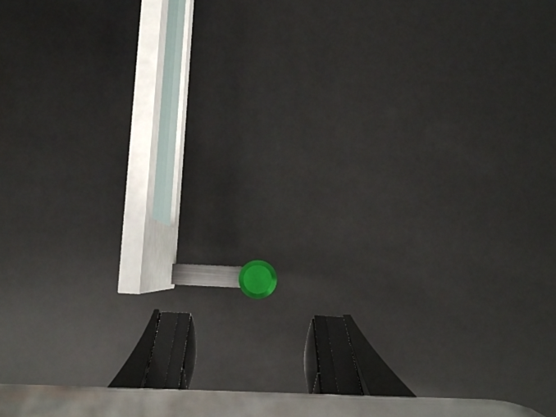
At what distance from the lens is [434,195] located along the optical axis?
0.271m

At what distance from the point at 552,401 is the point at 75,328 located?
0.871ft

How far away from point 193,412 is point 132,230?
15.1 cm

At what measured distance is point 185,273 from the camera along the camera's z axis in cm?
22.4

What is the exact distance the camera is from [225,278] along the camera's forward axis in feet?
0.735

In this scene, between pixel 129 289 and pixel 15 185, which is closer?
pixel 129 289

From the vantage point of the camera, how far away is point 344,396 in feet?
0.103

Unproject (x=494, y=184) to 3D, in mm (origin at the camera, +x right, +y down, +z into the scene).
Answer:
(124, -14, 273)

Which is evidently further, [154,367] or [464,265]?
[464,265]

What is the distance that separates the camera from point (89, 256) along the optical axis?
0.262 m

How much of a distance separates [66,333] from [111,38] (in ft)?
0.570

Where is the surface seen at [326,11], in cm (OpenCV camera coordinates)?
(2.9, -11.9, 28.5)

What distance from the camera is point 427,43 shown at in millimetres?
284

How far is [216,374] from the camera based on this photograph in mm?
255

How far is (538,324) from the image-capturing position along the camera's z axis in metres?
0.263

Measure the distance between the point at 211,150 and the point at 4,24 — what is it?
14.8 centimetres

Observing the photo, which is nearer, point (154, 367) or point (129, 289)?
point (154, 367)

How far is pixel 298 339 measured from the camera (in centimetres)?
25.8

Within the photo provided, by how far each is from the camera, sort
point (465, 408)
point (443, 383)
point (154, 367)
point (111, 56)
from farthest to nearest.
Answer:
point (111, 56), point (443, 383), point (154, 367), point (465, 408)

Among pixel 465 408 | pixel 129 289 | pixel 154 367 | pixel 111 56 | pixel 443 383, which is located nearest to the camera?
pixel 465 408

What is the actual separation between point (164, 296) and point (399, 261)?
0.134 meters

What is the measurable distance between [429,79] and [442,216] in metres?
0.082

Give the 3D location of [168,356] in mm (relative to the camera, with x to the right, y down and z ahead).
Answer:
(-32, 43, 133)
